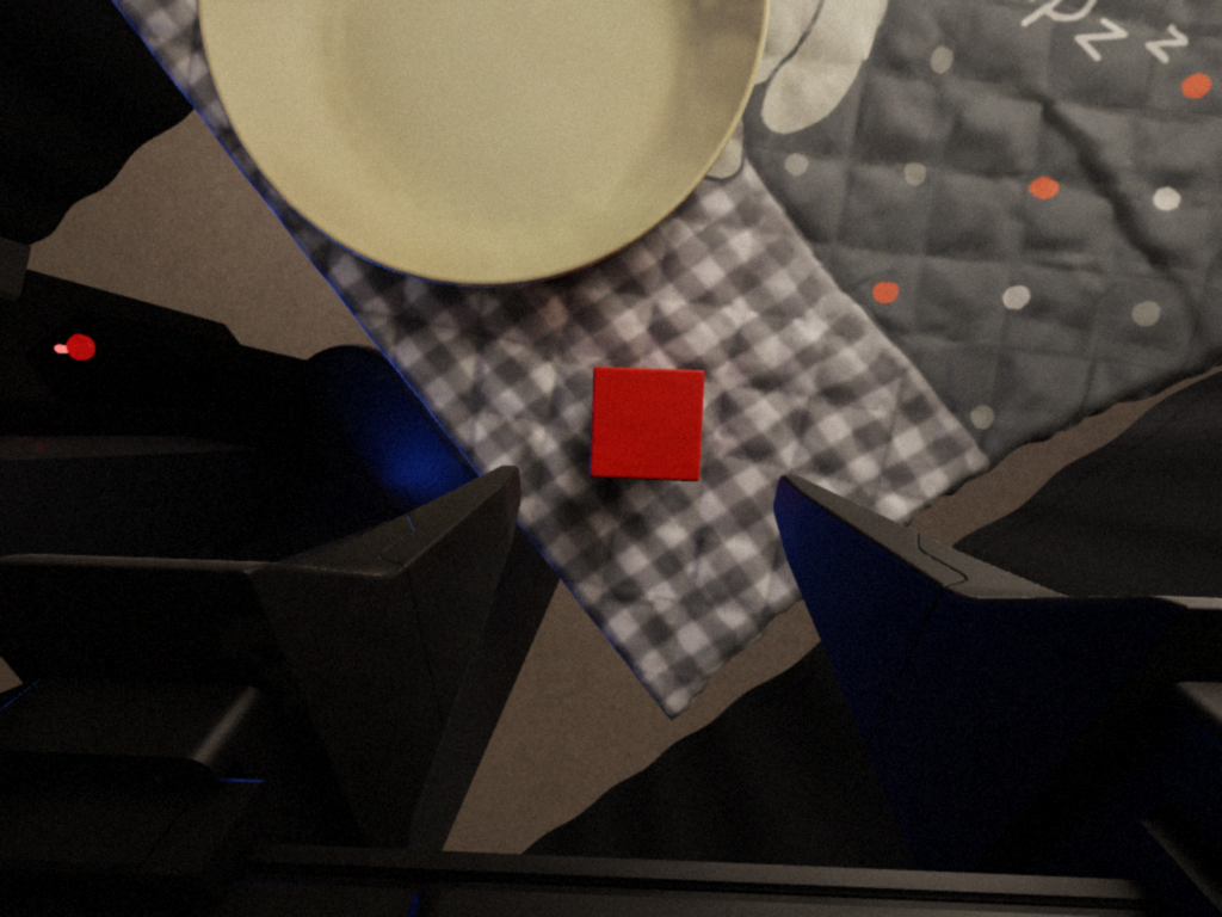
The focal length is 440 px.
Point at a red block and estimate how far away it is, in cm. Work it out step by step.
Location: (643, 407)
Edge pixels: (644, 479), (649, 369)
Apparent size = √((649 - 644)² + (479 - 369)²) = 110 px
Physical size ≈ 3.2 cm
Distance from the camera = focal length × physical size / apparent size = 440 × 3.2 / 110 = 12.8 cm
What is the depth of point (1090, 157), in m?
0.171
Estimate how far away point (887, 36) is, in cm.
17.2
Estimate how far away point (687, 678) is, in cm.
19.1
